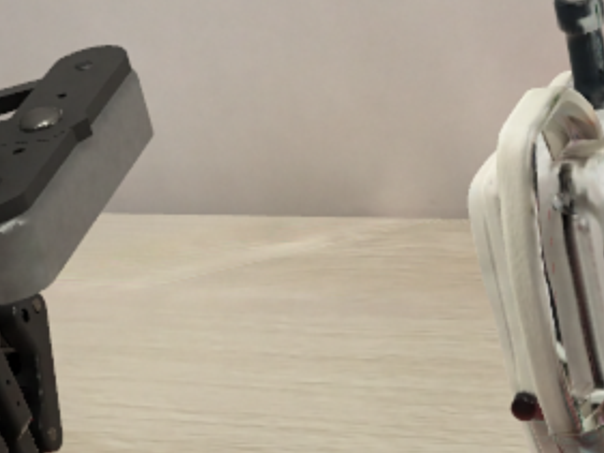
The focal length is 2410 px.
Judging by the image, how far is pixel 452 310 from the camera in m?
1.120

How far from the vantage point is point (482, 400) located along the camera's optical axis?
1040 millimetres

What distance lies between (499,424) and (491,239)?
305mm

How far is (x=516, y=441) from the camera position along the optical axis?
1003mm

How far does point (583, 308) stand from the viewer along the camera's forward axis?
720mm

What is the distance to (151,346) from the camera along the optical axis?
3.802 feet

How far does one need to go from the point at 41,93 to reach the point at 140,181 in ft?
1.610

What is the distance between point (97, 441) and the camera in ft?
3.570

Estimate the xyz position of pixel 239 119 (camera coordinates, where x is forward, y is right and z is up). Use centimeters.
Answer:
(124.0, -3.2, 5.5)

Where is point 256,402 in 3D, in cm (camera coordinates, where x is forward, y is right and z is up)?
(108.5, -2.0, -7.9)

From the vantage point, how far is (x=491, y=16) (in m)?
1.140

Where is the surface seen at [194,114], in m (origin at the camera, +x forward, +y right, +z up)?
(1.252, -0.055, 0.058)

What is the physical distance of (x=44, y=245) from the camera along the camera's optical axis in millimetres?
740

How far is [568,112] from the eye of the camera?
70.5cm
